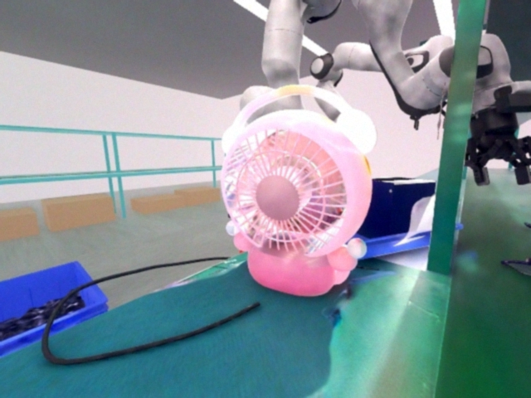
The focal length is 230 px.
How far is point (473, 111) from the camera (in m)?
0.512
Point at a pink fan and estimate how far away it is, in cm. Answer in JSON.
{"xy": [304, 215], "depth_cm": 39.8}
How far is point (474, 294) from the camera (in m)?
0.343
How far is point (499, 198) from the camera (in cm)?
107.0
